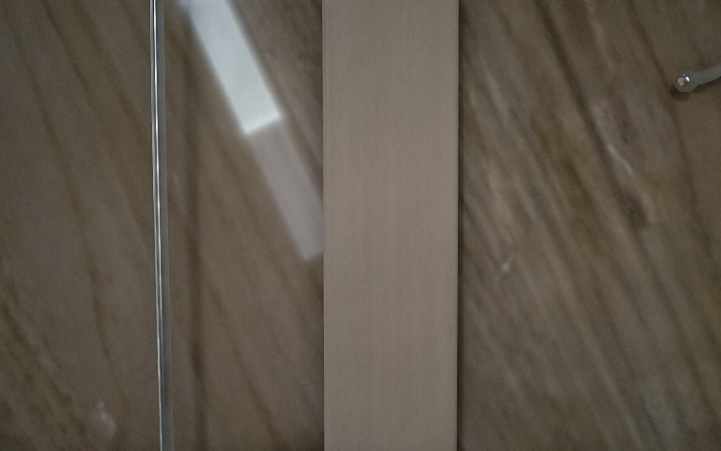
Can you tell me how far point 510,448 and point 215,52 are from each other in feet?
0.383

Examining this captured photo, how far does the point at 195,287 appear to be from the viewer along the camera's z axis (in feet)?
0.416

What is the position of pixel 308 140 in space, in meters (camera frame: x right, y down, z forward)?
(-0.012, -0.020, 0.126)

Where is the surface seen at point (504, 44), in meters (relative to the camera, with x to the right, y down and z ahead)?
(0.034, -0.042, 0.124)

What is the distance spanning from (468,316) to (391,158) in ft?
0.141

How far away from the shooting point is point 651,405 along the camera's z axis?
125 mm

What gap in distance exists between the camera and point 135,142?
0.126 metres

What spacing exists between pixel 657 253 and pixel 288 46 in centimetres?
9.9

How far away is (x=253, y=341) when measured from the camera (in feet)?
0.416

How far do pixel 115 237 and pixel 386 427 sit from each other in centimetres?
7.7

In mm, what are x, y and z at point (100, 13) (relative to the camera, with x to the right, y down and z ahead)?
(-61, -50, 126)

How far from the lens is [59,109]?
127 mm

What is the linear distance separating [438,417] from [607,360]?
44mm

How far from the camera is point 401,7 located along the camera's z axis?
4.35 inches

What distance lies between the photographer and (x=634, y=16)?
12.3 cm

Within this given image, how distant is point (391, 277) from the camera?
0.366ft

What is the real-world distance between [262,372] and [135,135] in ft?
0.209

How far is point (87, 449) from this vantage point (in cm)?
12.8
